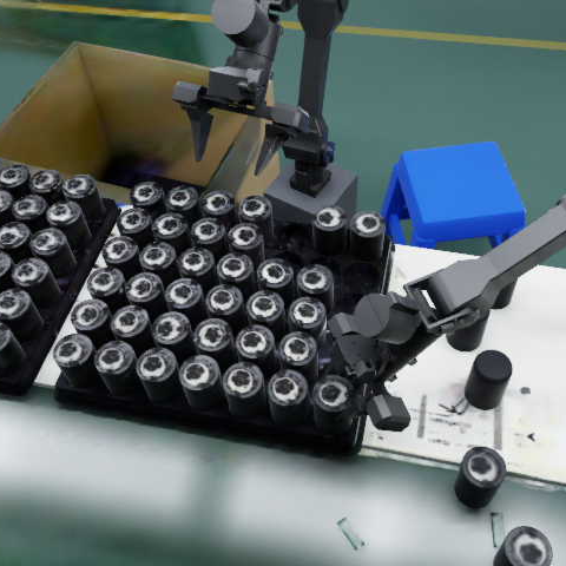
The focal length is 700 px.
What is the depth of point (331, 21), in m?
1.174
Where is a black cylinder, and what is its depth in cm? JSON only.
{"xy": [38, 274], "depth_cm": 118.8}
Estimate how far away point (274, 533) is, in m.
1.025
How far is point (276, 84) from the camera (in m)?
2.752
